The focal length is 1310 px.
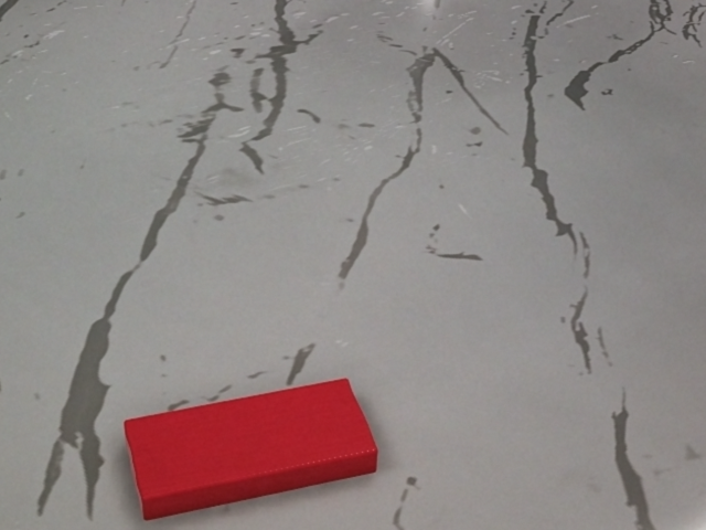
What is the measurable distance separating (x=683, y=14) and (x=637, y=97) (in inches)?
1.95

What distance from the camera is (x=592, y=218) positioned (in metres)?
0.303

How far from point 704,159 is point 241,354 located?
0.131m

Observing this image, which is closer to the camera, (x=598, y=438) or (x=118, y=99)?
(x=598, y=438)

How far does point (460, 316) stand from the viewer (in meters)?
0.275

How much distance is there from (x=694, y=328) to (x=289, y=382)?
3.39 inches

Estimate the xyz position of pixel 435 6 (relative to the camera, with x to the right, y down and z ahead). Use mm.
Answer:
(24, -74, 377)

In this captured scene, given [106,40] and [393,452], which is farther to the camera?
[106,40]

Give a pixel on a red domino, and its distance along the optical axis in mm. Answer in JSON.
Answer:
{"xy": [225, 472], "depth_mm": 232}

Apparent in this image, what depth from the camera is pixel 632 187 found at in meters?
0.313

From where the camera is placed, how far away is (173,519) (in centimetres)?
23.1

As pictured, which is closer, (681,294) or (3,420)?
(3,420)

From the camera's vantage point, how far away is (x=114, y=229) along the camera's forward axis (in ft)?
0.962

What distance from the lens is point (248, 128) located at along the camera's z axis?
12.82 inches

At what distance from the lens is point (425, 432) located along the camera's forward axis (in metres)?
0.249

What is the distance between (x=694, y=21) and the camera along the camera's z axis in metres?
0.375

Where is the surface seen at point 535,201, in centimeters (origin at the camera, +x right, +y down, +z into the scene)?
(4.3, -1.5, 30.7)

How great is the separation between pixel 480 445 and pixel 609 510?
0.027 metres
